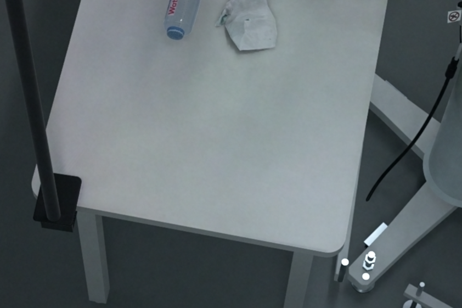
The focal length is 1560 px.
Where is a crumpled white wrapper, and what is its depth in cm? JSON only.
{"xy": [256, 23], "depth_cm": 300.6}
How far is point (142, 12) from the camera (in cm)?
303.8
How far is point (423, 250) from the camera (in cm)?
368.9
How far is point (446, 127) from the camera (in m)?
3.420
